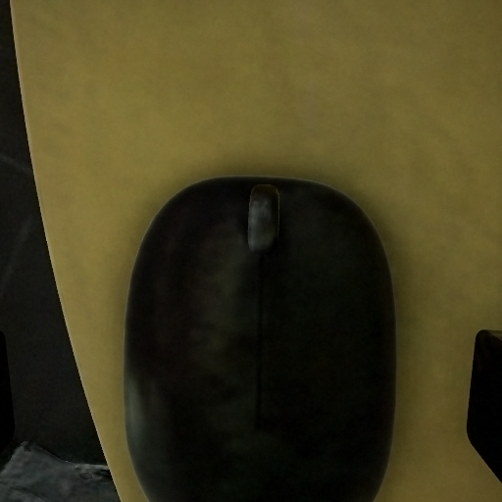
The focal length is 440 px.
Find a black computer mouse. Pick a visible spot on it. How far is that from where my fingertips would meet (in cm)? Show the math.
Where the fingertips would meet: at (241, 352), depth ~ 9.0 cm
Black computer mouse: at (281, 410), depth ~ 8.2 cm
Forward = object depth - fingertip depth = 8.2 - 9.0 = -0.8 cm
Right of the fingertips ~ 0.8 cm
Down from the fingertips ~ 0.9 cm
Straight-line distance = sqrt(forward**2 + right**2 + down**2) = sqrt((-0.8)**2 + 0.8**2 + 0.9**2) = 1.4 cm
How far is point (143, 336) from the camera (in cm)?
8.8
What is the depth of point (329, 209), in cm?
9.0
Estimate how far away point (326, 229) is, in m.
0.088
